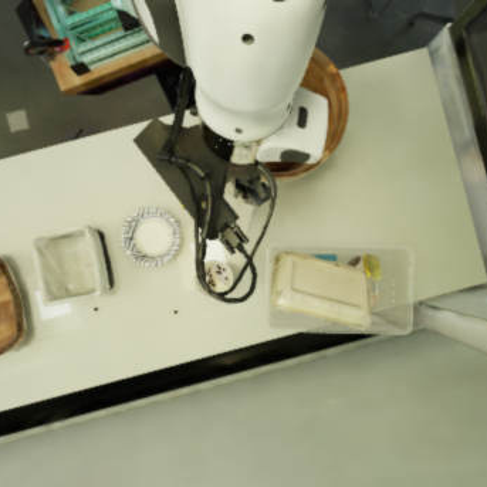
When you look at this photo, can you tell me which of the two, the basket or the beige takeout container, is positioned farther away from the camera that took it?
the basket
Determine the length of the beige takeout container. Measure in cm. Roughly is fine.
23 cm
What's the actual width of the beige takeout container in cm? Roughly is fine.
14 cm
